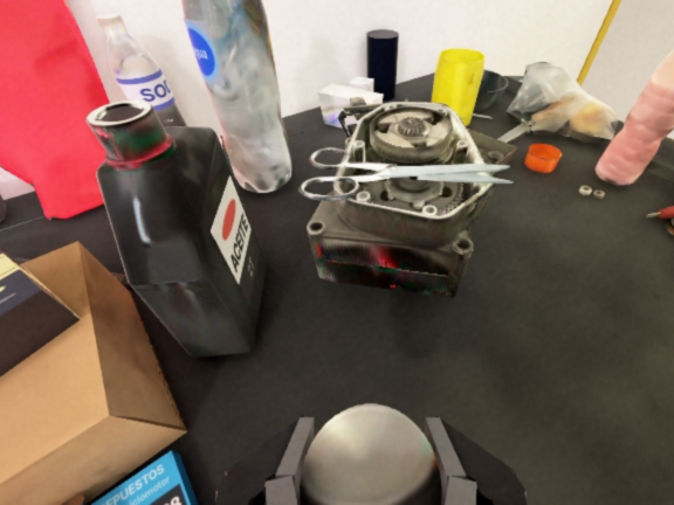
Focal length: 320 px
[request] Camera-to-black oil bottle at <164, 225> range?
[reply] The black oil bottle at <164, 225> has a depth from the camera of 224 mm.
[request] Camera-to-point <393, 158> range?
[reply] Point <393, 158> has a depth from the camera of 305 mm.
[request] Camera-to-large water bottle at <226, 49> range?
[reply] The large water bottle at <226, 49> has a depth from the camera of 353 mm.
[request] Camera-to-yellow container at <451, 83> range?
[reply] The yellow container at <451, 83> has a depth from the camera of 533 mm.
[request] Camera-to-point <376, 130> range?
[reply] Point <376, 130> has a depth from the camera of 334 mm.
